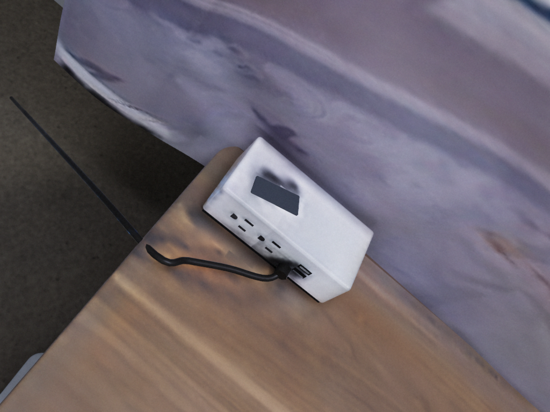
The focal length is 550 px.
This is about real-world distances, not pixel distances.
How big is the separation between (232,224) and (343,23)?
0.186 m

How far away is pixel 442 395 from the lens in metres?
0.534

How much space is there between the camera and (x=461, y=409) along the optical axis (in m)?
0.540

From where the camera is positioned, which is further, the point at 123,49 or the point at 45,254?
the point at 45,254

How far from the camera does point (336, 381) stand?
0.480 metres

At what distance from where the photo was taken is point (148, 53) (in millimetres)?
462

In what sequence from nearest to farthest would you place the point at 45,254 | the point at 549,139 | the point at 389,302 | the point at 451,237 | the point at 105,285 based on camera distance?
the point at 549,139, the point at 105,285, the point at 451,237, the point at 389,302, the point at 45,254

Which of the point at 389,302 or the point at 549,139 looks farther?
the point at 389,302

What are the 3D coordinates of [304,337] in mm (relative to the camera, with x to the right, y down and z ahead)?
(26, 114, 482)

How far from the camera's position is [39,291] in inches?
47.86

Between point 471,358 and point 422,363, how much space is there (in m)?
0.070

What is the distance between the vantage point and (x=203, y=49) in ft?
1.454

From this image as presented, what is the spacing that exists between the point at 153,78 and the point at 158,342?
0.739ft

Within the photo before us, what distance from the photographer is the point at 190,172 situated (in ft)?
5.051

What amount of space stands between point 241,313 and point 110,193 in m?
1.017

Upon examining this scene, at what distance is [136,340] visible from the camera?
16.02 inches

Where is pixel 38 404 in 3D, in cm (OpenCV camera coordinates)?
(-15.3, 12.9, 35.9)

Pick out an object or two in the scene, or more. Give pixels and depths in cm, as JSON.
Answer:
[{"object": "white power outlet box", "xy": [260, 211], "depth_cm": 45.1}]
